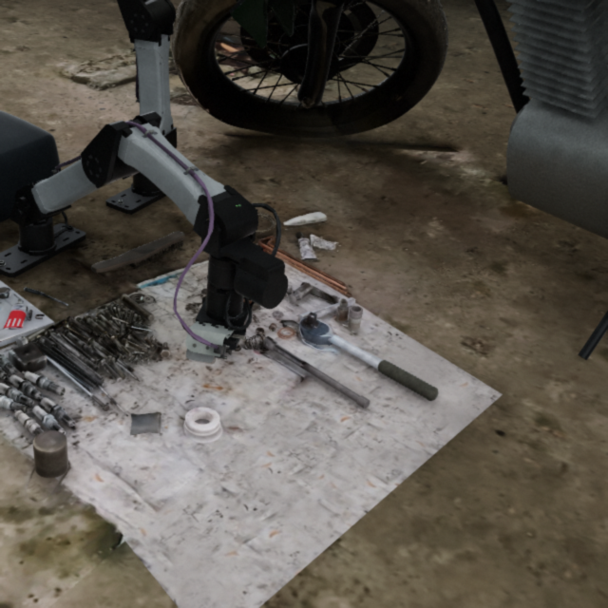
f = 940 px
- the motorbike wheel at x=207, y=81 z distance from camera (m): 2.12
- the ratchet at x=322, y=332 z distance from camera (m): 1.59
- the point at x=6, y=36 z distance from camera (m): 2.79
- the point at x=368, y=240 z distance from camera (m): 1.92
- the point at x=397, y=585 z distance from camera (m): 1.16
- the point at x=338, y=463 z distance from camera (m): 1.34
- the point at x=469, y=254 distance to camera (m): 1.91
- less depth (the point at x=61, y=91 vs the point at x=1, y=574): point at x=1, y=574
